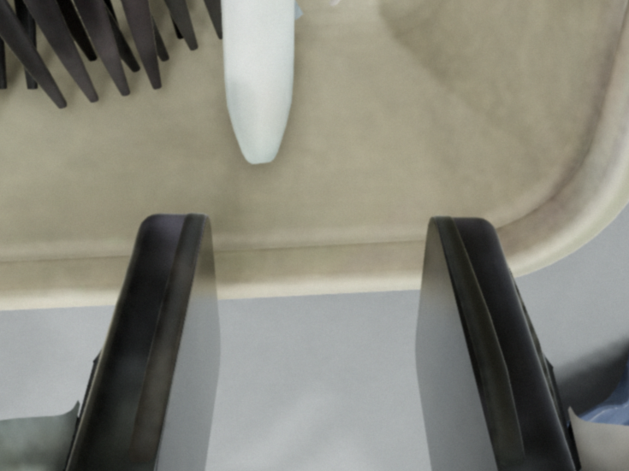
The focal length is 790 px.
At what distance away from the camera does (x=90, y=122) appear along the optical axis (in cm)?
14.3

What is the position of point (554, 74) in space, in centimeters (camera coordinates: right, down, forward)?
(3.6, -2.4, 12.0)

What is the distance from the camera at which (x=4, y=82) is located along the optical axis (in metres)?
0.144

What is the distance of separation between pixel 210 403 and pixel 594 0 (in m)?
0.073

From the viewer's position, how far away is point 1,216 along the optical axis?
135 mm

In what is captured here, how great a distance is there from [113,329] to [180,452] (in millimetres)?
12

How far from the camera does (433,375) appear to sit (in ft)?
0.265

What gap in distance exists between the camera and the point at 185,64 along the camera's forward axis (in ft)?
0.484

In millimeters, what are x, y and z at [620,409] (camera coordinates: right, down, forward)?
(91, 51, 234)

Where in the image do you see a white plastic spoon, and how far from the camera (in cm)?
(269,85), 12.1 cm

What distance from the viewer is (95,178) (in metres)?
0.138

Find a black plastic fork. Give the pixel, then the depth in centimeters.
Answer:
(7, 24), 12.0 centimeters

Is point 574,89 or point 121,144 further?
point 121,144

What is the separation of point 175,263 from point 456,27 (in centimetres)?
8.8

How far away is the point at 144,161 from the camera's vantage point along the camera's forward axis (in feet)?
0.457

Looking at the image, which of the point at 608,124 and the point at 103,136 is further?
the point at 103,136

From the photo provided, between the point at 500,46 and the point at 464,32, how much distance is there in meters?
0.010

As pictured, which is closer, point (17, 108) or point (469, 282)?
point (469, 282)

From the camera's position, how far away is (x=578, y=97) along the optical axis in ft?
0.381
